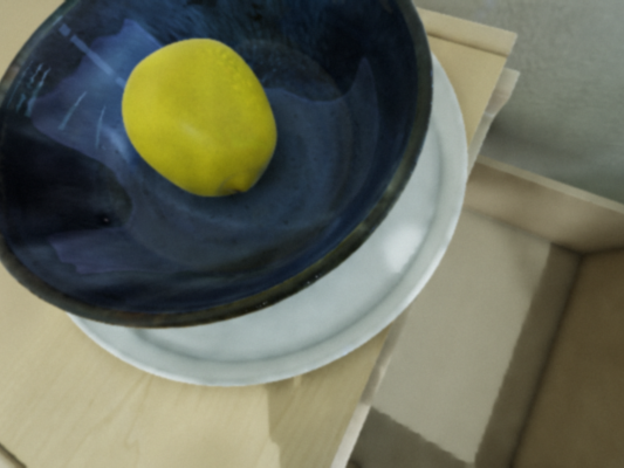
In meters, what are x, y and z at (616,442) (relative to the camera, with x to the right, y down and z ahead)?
(0.222, 0.153, 0.201)

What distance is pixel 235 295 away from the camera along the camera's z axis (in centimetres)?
8.5

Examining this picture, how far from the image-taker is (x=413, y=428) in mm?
282

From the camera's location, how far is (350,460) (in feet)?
0.917

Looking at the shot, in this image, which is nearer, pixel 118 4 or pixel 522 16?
pixel 118 4

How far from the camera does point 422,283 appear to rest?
5.03 inches

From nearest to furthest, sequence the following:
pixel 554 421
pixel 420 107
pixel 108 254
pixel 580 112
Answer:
pixel 420 107
pixel 108 254
pixel 554 421
pixel 580 112

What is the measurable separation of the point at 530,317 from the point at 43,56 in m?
0.451

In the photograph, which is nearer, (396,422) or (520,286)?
(396,422)

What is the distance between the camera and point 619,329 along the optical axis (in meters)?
0.236

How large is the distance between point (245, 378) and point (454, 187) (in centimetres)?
14.4

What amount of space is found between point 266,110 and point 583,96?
1.200ft

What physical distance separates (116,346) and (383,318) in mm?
138

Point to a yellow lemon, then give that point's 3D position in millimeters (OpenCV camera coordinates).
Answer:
(224, 123), at (-35, -43, 100)

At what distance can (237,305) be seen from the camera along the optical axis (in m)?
0.074

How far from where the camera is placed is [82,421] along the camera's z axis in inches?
5.56

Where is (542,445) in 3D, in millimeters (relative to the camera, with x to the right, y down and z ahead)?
(212, 195, 250)

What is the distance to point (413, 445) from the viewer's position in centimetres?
27.9
